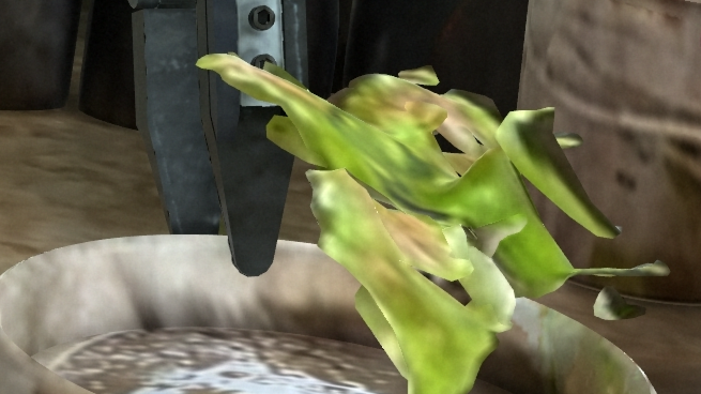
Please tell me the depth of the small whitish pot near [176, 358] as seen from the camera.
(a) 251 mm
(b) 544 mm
b
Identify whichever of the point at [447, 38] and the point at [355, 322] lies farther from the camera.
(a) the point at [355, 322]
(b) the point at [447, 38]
b
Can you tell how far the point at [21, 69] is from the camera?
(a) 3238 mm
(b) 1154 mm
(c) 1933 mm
b
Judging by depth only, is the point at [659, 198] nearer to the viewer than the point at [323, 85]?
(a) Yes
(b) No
a
